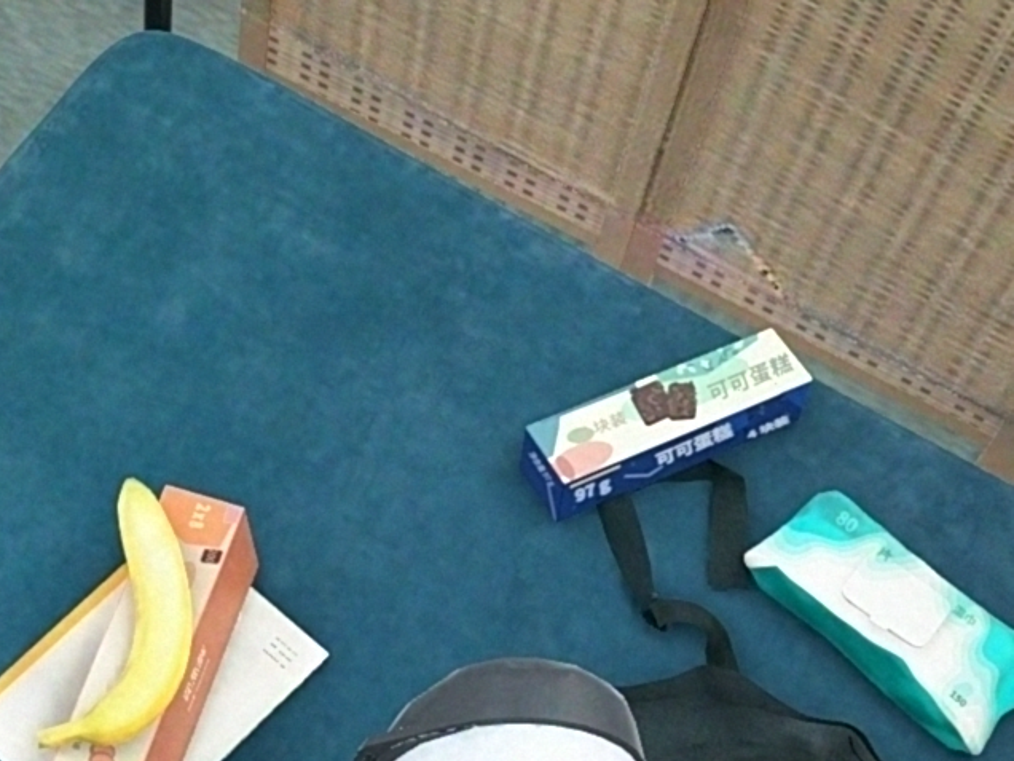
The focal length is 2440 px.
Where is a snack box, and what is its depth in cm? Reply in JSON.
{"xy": [630, 449], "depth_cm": 172.4}
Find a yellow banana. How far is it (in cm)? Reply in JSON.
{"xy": [145, 557], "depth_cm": 158.6}
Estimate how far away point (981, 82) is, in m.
2.16
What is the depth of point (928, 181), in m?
2.30
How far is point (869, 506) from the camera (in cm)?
178.2
